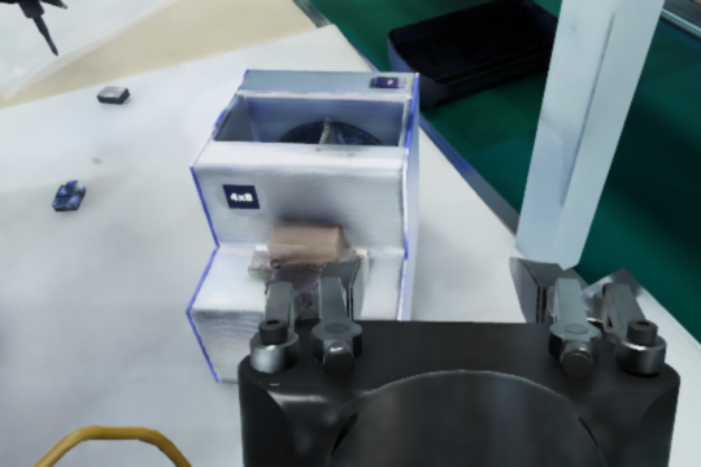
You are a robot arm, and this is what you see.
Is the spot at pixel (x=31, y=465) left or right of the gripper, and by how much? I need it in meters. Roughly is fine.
0.25m to the left.
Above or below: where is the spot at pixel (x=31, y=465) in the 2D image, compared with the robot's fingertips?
Below.
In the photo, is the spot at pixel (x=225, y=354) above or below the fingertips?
Below.
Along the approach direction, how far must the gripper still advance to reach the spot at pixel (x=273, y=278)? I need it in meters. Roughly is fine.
0.09m.
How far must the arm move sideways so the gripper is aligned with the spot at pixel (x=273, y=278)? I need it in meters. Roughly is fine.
0.09m to the left.
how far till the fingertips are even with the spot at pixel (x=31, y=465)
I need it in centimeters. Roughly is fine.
9cm.
